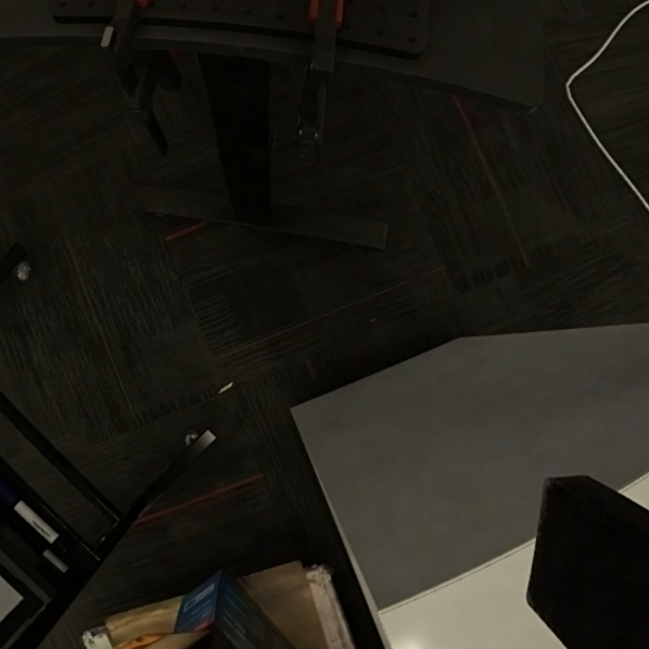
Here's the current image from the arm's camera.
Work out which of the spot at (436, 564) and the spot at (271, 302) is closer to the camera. The spot at (436, 564).
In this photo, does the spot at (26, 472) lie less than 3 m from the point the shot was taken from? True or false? True.
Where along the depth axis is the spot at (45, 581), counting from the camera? Around 0.64 m.
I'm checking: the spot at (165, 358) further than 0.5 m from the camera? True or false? True.
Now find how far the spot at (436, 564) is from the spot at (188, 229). Around 1.16 m.
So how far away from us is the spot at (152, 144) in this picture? Around 1.32 m.
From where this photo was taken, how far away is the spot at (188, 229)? Around 1.32 m.
